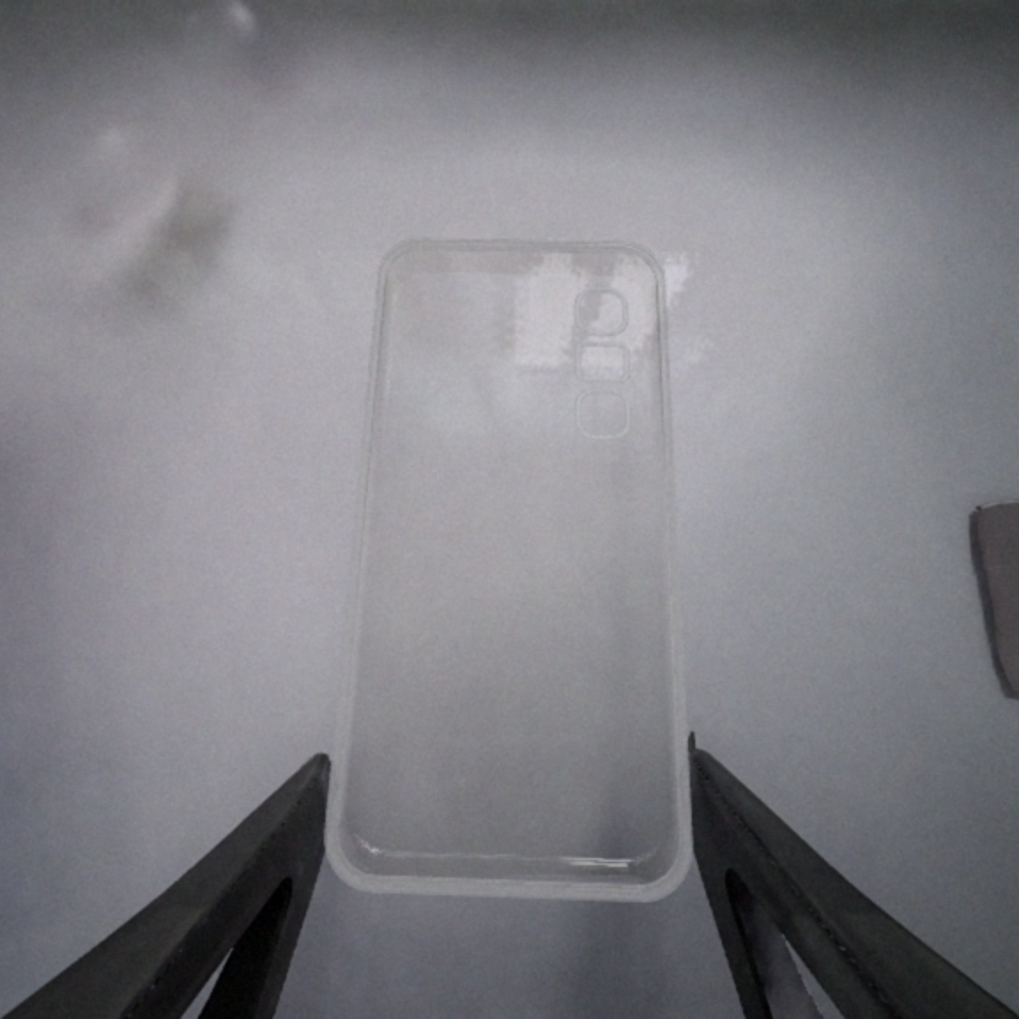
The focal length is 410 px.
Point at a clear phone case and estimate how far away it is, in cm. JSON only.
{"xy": [512, 384], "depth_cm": 10.9}
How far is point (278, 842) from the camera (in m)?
0.07
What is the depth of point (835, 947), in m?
0.05
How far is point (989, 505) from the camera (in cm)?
13.1
